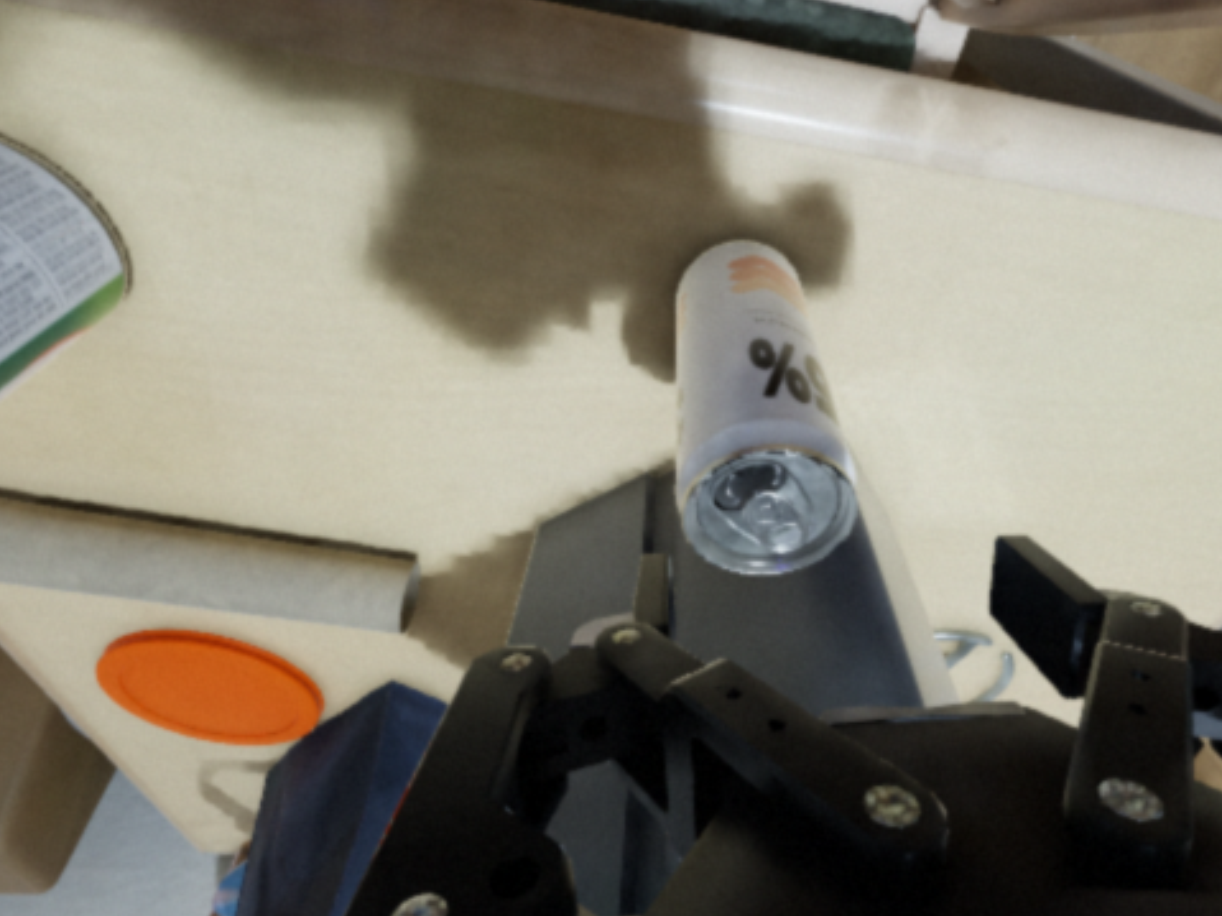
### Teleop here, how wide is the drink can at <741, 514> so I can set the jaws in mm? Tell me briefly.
53 millimeters or so.

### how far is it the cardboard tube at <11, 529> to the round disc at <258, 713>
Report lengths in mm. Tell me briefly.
Around 240 millimeters, point to point.

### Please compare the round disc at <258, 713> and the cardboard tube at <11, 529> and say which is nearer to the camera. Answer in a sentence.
The nearer one is the cardboard tube.

